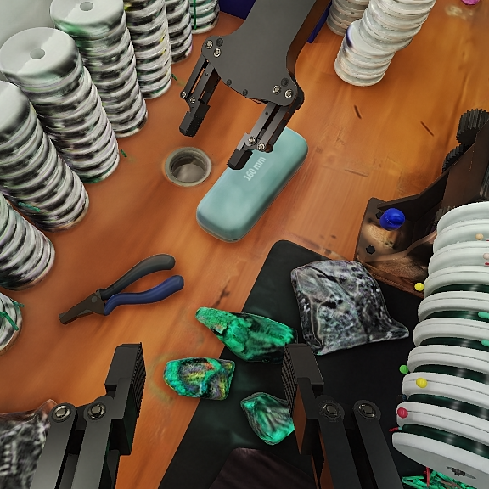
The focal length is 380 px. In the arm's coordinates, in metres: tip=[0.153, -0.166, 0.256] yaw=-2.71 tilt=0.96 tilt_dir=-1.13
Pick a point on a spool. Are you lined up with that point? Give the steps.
Spool: pixel (481, 347)
Where the gripper would land if lowered straight down: (210, 391)
Error right in the image ≈ 0.139 m
Error up in the image ≈ 0.013 m
Image right, in the arm's axes = (cos(yaw), sin(yaw)) = (cos(-2.71), sin(-2.71)) = (-0.908, -0.418)
Image up, in the arm's axes = (-sin(yaw), cos(yaw)) = (0.418, -0.908)
Move = error right · image right + error up · image up = 0.139 · (-0.908, -0.418) + 0.013 · (0.418, -0.908) = (-0.121, -0.070) m
Goal = tip + move = (0.153, -0.166) + (-0.121, -0.070) = (0.032, -0.236) m
Length of the move = √((-0.121)² + (-0.070)²) = 0.140 m
Lined up (within 0.02 m)? 0.140 ≥ 0.02, so no
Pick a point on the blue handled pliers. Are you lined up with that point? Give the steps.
Blue handled pliers: pixel (176, 280)
Where the gripper would land if lowered straight down: (210, 391)
Error right in the image ≈ -0.034 m
Error up in the image ≈ 0.105 m
Image right, in the arm's axes = (cos(yaw), sin(yaw)) = (cos(-2.71), sin(-2.71)) = (-0.908, -0.418)
Image up, in the arm's axes = (-sin(yaw), cos(yaw)) = (0.418, -0.908)
Move = error right · image right + error up · image up = -0.034 · (-0.908, -0.418) + 0.105 · (0.418, -0.908) = (0.075, -0.081) m
Goal = tip + move = (0.153, -0.166) + (0.075, -0.081) = (0.228, -0.247) m
Length of the move = √(0.075² + (-0.081)²) = 0.110 m
Lined up (within 0.02 m)? 0.110 ≥ 0.02, so no
